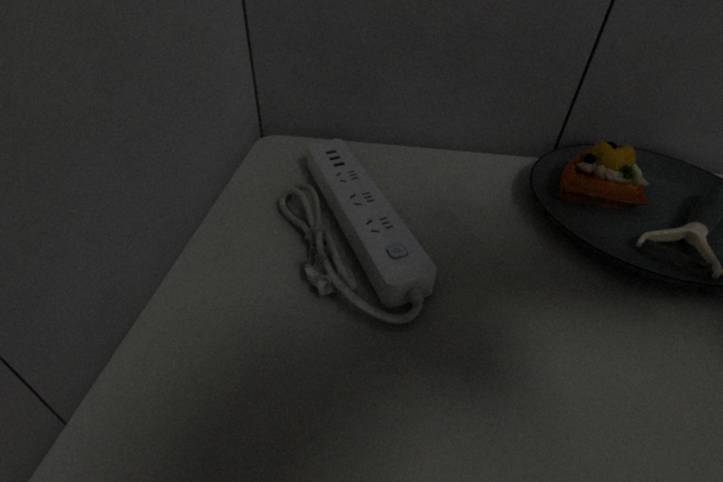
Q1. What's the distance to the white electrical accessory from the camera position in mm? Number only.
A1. 356

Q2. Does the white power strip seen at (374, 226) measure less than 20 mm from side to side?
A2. Nope.

